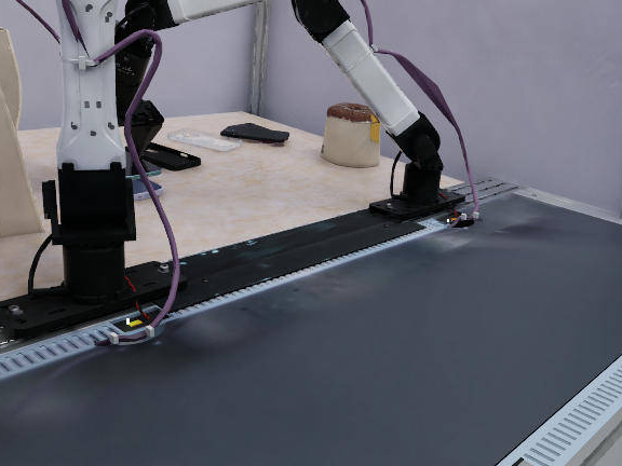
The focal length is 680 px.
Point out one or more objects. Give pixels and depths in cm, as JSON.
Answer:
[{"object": "brown-topped cream cylinder", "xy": [348, 125], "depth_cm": 136.8}, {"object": "clear phone case", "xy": [210, 137], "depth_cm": 150.3}]

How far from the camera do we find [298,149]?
1502 mm

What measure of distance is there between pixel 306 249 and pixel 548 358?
0.36 meters

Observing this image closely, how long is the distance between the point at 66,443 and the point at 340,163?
95.2 centimetres

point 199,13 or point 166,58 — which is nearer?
point 199,13

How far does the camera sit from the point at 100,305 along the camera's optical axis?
28.45 inches

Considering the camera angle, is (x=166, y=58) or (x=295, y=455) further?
(x=166, y=58)

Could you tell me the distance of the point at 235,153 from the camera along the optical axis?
1.42 metres

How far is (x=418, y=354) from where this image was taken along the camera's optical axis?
2.323ft

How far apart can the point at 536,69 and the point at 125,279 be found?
3.022 feet

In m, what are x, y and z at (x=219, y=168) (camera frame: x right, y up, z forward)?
(-0.173, 0.122, 1.303)

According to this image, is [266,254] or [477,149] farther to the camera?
[477,149]

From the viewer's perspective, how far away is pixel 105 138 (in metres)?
0.69

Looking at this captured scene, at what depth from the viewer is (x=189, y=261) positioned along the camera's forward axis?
2.893 ft

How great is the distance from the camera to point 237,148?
4.786ft

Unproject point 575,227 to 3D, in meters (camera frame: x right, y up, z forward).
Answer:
(0.455, 0.010, 1.157)

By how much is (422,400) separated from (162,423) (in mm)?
234

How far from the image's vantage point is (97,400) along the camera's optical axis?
0.59 meters
